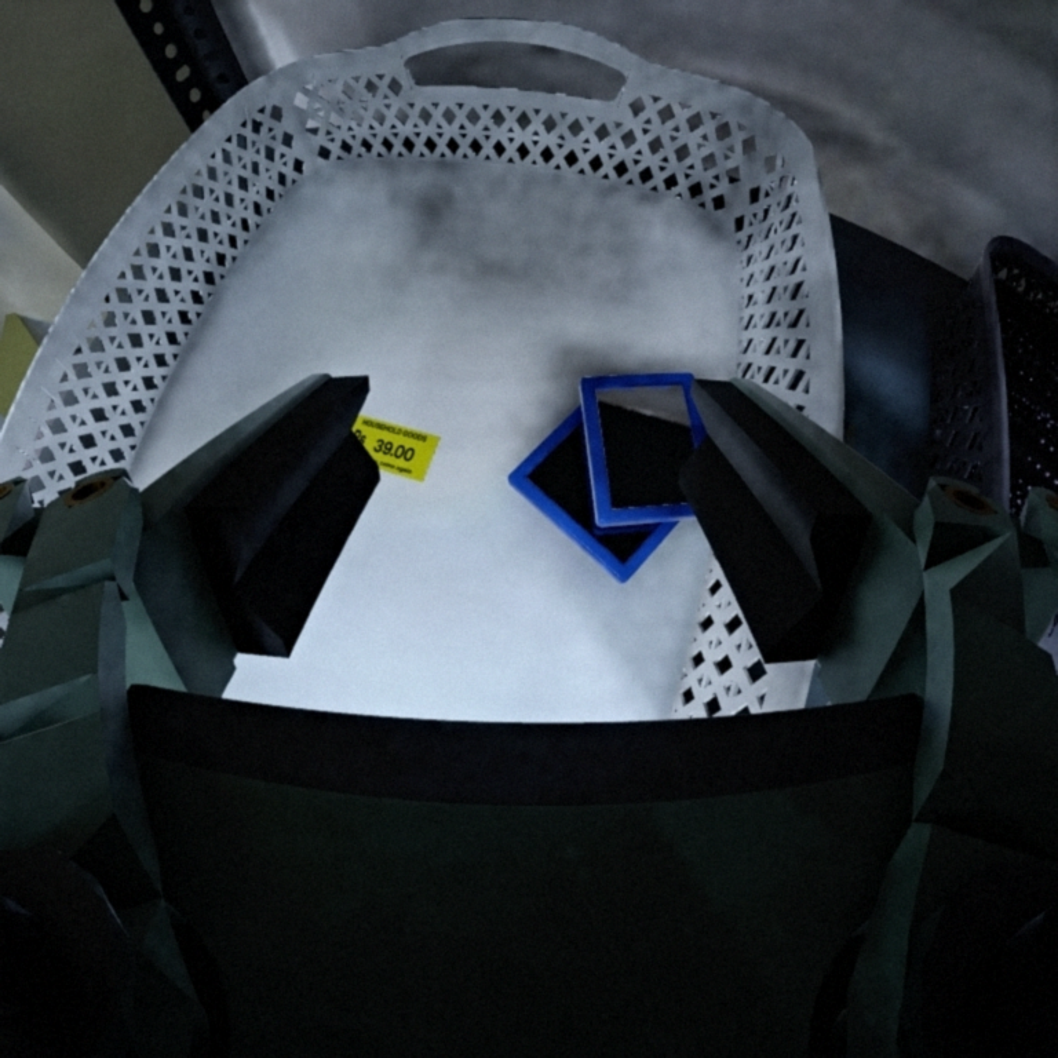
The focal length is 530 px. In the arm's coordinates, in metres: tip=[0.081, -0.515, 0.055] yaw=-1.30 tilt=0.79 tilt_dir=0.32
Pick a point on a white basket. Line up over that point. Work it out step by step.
White basket: pixel (502, 266)
Where the gripper would land: (541, 523)
Gap right in the image ≈ -0.017 m
Gap up in the image ≈ 0.113 m
Image right, in the arm's axes = (cos(yaw), sin(yaw)) = (cos(-1.30), sin(-1.30)) = (0.267, -0.964)
Image up, in the arm's axes = (-sin(yaw), cos(yaw)) = (0.964, 0.267)
Move = gap right × image right + gap up × image up = -0.017 × (0.267, -0.964) + 0.113 × (0.964, 0.267) = (0.104, 0.047) m
Goal = tip + move = (0.081, -0.515) + (0.104, 0.047) = (0.185, -0.468) m
Length of the move = √(0.104² + 0.047²) = 0.114 m
Already lined up (within 0.02 m)? 0.114 ≥ 0.02, so no
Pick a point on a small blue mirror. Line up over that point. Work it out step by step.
Small blue mirror: pixel (555, 463)
Where the gripper would land: (541, 523)
Gap right in the image ≈ 0.004 m
Gap up in the image ≈ 0.020 m
Image right, in the arm's axes = (cos(yaw), sin(yaw)) = (cos(-1.30), sin(-1.30)) = (0.267, -0.964)
Image up, in the arm's axes = (-sin(yaw), cos(yaw)) = (0.964, 0.267)
Move = gap right × image right + gap up × image up = 0.004 × (0.267, -0.964) + 0.020 × (0.964, 0.267) = (0.020, 0.001) m
Goal = tip + move = (0.081, -0.515) + (0.020, 0.001) = (0.101, -0.514) m
Length of the move = √(0.020² + 0.001²) = 0.02002 m
Already lined up (within 0.02 m)? 0.02002 ≥ 0.02, so no
